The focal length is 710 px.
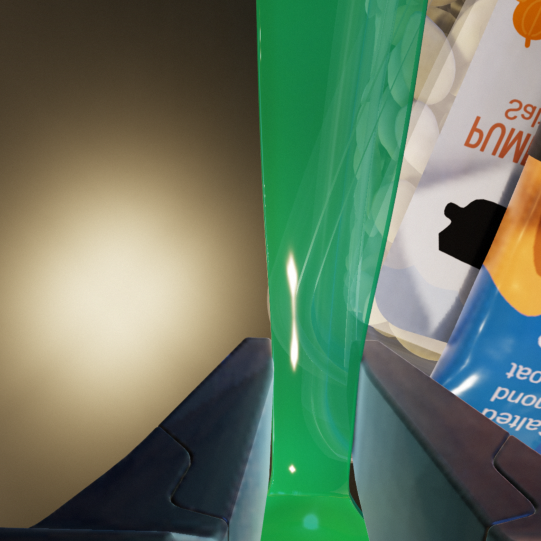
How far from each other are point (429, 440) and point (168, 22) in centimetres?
14.8

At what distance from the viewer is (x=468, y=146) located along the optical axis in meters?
0.138

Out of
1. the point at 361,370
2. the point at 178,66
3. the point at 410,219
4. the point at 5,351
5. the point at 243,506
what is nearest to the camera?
the point at 243,506

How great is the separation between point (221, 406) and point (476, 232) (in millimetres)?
81

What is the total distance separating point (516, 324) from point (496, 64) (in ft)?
0.156

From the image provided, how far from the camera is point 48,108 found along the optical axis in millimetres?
199

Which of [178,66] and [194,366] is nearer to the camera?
[178,66]

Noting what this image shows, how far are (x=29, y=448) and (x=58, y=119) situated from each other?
117 mm

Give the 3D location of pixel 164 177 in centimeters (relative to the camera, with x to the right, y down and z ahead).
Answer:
(-3.1, -2.7, 20.7)

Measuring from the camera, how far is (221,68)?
0.195 meters

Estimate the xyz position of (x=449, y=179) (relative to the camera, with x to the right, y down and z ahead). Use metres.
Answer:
(0.035, -0.018, 0.140)

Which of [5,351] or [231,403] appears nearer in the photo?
[231,403]

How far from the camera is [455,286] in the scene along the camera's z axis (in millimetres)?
149

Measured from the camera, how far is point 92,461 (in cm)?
24.8

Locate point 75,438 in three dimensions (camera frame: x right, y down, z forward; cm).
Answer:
(-6.7, 5.8, 24.4)

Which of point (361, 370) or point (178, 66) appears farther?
point (178, 66)

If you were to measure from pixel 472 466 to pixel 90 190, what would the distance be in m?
0.162

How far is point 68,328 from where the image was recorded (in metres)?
0.227

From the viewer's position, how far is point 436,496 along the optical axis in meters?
0.072

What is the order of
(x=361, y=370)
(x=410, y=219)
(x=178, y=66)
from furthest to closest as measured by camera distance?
1. (x=178, y=66)
2. (x=410, y=219)
3. (x=361, y=370)

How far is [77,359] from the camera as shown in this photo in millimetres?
231

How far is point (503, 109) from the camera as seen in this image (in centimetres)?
13.5

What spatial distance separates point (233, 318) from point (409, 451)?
0.488ft
